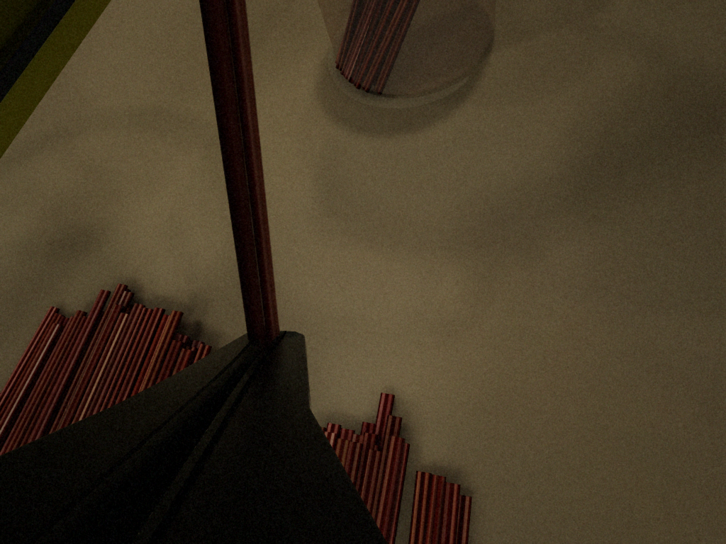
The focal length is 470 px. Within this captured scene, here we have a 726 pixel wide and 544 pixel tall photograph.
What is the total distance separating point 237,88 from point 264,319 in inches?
1.41

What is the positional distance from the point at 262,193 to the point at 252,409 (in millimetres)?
32

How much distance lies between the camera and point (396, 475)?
0.171m

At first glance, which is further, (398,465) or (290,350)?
(398,465)

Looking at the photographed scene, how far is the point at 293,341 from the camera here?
78 mm

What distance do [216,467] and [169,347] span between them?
7.54 inches

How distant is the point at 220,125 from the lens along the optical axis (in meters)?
0.061

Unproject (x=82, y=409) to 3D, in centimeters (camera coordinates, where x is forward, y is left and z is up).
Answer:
(21.2, 12.6, -6.2)

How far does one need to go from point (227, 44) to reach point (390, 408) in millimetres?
158

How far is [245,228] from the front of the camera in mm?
68

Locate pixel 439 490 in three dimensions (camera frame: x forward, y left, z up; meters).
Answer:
(0.173, -0.028, -0.080)

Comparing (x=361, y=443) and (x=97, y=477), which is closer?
(x=97, y=477)

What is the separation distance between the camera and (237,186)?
65 millimetres

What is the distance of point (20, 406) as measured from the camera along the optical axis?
0.224 meters

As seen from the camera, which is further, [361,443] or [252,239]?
[361,443]

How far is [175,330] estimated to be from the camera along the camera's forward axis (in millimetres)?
215

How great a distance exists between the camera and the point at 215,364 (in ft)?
0.212
